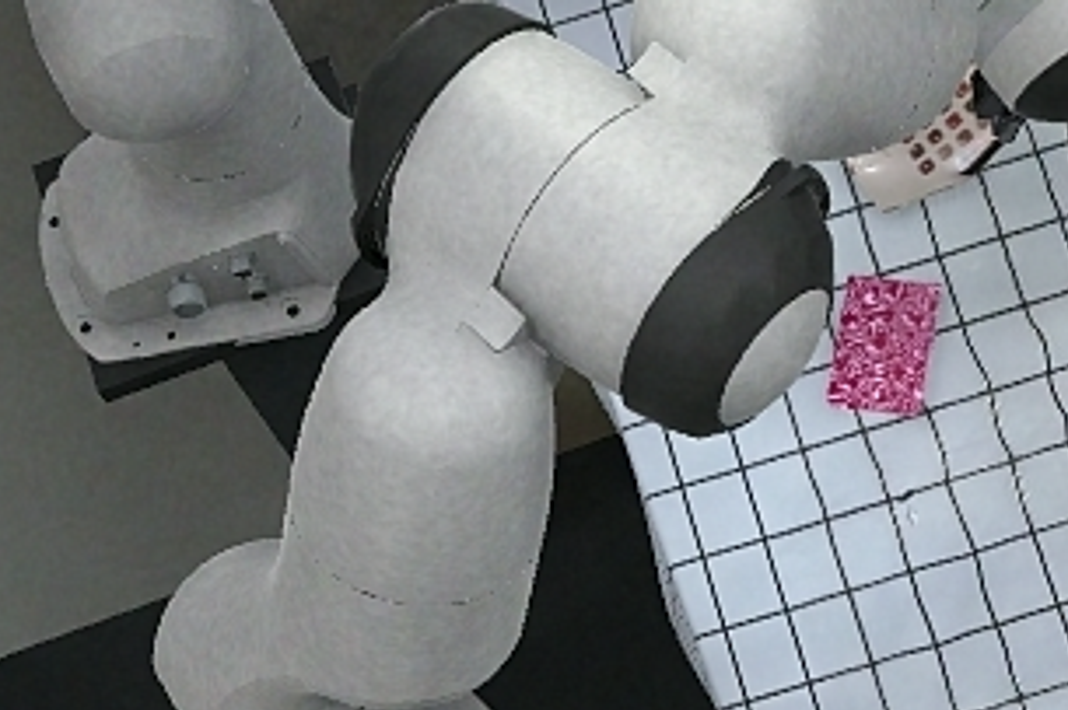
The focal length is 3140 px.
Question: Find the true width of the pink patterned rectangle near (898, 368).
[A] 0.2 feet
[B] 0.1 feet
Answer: [A]

